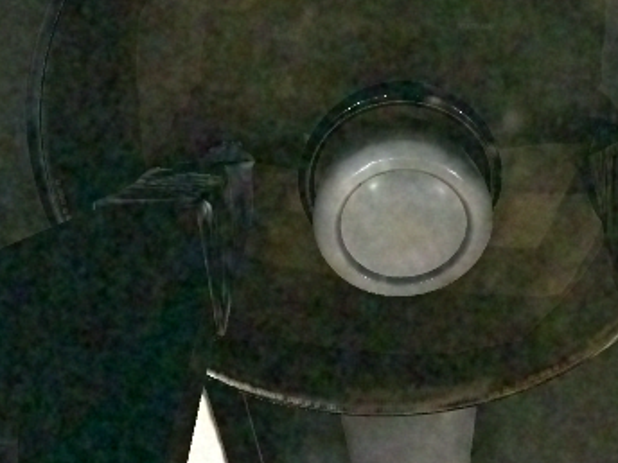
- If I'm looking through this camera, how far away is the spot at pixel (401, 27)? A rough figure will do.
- About 0.14 m from the camera.
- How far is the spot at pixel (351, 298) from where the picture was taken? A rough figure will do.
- Roughly 0.16 m.
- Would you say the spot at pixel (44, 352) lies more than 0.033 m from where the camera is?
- Yes.
